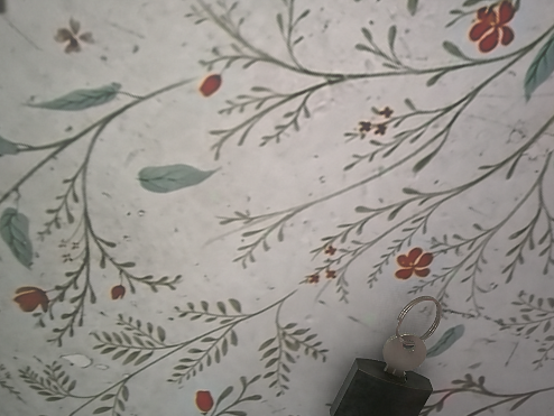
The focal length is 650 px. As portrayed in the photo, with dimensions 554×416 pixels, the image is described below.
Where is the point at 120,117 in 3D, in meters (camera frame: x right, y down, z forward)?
(-0.052, -0.030, 0.216)

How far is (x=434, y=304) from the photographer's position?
252 millimetres

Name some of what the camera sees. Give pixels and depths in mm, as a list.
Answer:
- silver key (416, 353): 251 mm

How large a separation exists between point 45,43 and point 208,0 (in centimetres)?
5.3

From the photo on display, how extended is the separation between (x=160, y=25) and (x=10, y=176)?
0.074 metres

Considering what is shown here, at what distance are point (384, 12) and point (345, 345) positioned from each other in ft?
0.419

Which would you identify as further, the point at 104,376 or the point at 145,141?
the point at 104,376

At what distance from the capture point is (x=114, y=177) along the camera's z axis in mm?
225

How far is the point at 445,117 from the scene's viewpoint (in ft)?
0.724

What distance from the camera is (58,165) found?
8.75 inches

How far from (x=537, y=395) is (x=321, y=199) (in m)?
0.131

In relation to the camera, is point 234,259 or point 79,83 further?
point 234,259

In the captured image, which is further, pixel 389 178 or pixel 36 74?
pixel 389 178

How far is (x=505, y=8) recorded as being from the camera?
0.678ft

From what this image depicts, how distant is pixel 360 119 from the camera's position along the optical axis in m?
0.220

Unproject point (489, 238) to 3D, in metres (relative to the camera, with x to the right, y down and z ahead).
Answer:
(0.078, 0.011, 0.241)

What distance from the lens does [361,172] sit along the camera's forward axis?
0.228 meters

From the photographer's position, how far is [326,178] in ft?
0.749
